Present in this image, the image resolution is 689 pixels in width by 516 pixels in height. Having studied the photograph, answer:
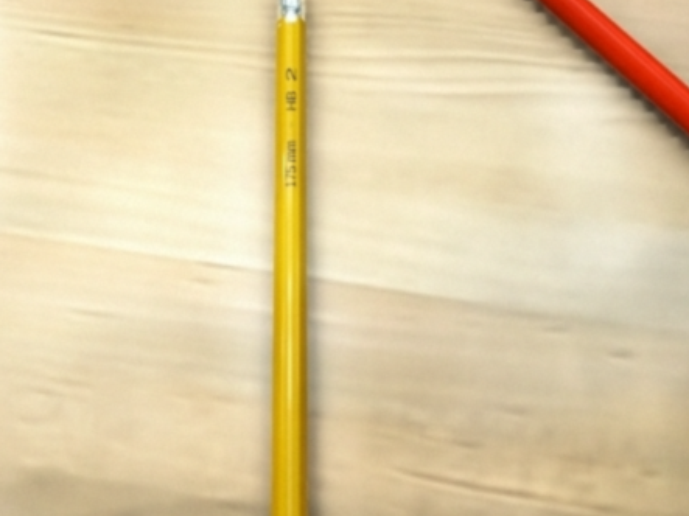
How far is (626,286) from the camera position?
0.506 ft

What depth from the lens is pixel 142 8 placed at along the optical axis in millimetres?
159

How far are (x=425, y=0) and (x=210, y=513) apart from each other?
0.143m

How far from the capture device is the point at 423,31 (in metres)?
0.166

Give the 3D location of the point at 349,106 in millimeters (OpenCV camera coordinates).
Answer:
(1, -40, 158)

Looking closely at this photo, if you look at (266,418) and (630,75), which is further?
(630,75)

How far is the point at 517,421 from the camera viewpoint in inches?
5.66

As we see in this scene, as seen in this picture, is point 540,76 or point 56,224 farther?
point 540,76

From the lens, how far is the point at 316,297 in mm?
146

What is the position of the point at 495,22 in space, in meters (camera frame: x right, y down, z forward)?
(0.041, -0.065, 0.169)

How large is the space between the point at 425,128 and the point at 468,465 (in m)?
0.084

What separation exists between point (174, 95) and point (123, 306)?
0.187 ft

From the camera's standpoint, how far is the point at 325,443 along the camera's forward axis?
0.138 m

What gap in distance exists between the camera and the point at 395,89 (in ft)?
0.528

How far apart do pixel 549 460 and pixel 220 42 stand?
13.3 cm

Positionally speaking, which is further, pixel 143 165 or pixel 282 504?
pixel 143 165

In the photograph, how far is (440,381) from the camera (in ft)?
0.473
